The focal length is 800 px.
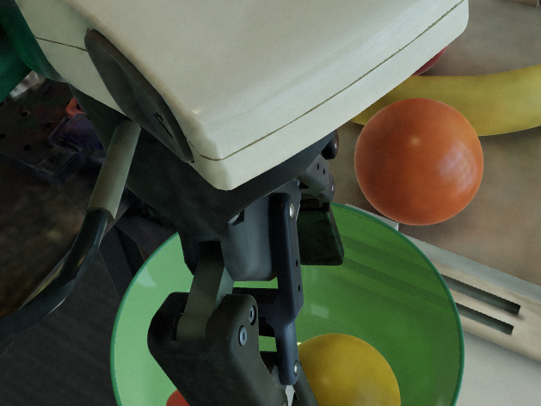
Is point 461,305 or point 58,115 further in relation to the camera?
point 58,115

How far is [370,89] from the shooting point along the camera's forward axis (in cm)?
15.1

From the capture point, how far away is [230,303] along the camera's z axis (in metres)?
0.232

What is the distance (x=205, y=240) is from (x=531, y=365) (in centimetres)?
25.0

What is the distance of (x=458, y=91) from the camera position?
487 mm

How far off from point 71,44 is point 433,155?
0.285m

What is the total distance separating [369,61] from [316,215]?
0.191m

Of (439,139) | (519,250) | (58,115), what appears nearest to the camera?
(439,139)

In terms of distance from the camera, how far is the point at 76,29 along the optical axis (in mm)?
163

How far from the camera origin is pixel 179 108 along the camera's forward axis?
0.140 m

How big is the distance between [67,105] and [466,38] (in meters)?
0.300

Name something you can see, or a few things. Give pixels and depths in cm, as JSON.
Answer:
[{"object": "orange fruit", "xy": [405, 181], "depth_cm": 42.9}]

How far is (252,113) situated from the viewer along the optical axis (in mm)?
141

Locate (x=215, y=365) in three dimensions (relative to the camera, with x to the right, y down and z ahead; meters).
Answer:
(-0.016, 0.046, 0.226)

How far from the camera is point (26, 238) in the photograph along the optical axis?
54.3 cm

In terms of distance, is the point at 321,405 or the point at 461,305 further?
the point at 461,305

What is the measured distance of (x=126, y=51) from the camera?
14.8 cm

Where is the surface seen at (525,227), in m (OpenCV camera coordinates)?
(0.148, 0.014, 0.469)
